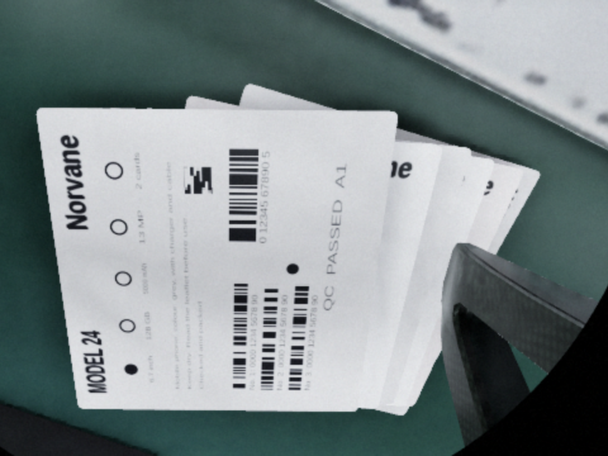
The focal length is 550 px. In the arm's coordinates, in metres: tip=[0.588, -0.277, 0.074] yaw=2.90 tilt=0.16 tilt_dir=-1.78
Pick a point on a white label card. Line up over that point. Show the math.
White label card: at (266, 290)
Where the gripper would land: (215, 240)
Gap right in the image ≈ 0.012 m
Gap up in the image ≈ -0.014 m
Image right, in the arm's axes = (cos(yaw), sin(yaw)) = (cos(2.90), sin(2.90)) = (-0.971, 0.239)
Image up, in the arm's axes = (-sin(yaw), cos(yaw)) = (-0.239, -0.971)
Move = gap right × image right + gap up × image up = 0.012 × (-0.971, 0.239) + (-0.014) × (-0.239, -0.971) = (-0.008, 0.016) m
New position = tip + move = (0.588, -0.277) + (-0.008, 0.016) = (0.580, -0.261) m
Distance to move = √((-0.008)² + 0.016²) = 0.018 m
Lined up to begin with (within 0.02 m)? 0.018 < 0.02, so yes
